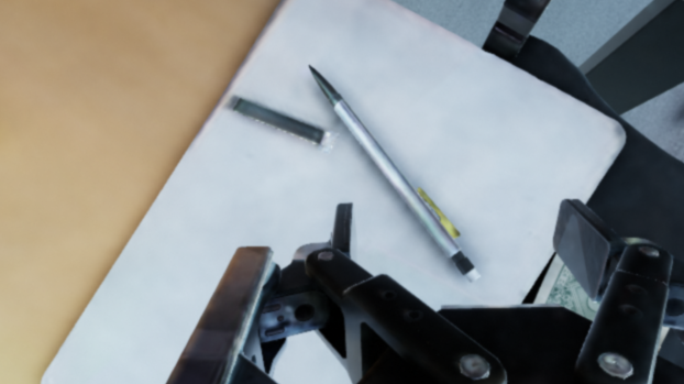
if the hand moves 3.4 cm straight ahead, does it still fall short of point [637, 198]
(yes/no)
yes

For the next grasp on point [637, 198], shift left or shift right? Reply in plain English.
Point [637, 198] lies to the gripper's right.

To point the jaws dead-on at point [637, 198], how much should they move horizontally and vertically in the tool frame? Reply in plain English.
It's 11.1 cm right and 1.7 cm down.

